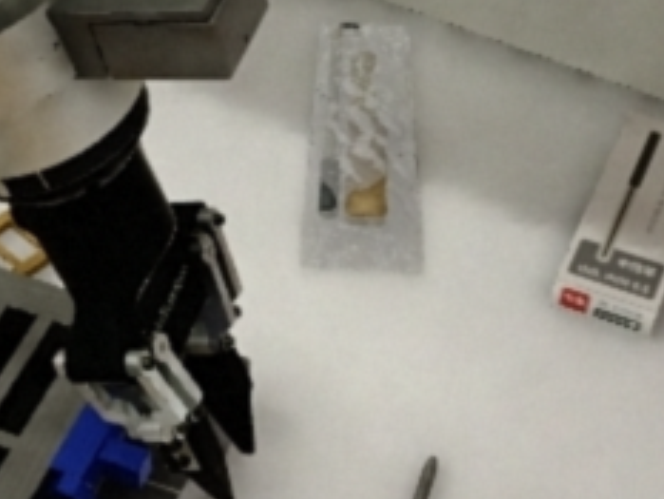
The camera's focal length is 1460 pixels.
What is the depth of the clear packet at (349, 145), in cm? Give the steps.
Physical size ≈ 6.1 cm
Endpoints: (311, 144), (415, 149)
Apparent size = √((415 - 311)² + (149 - 144)²) = 104 px
Depth = focal length · physical size / apparent size = 1460 · 6.1 / 104 = 85.6 cm
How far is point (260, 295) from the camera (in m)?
0.79
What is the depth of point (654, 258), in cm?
78.0
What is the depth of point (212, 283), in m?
0.58
